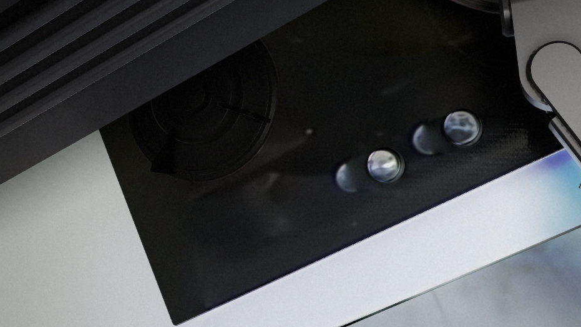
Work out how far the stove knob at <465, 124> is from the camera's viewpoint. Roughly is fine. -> ~82 cm
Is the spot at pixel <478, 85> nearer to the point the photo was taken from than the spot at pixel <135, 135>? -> yes
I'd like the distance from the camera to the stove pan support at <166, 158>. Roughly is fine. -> ~94 cm
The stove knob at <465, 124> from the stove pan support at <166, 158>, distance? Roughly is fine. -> ~38 cm
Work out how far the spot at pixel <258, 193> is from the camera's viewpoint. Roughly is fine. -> ~94 cm
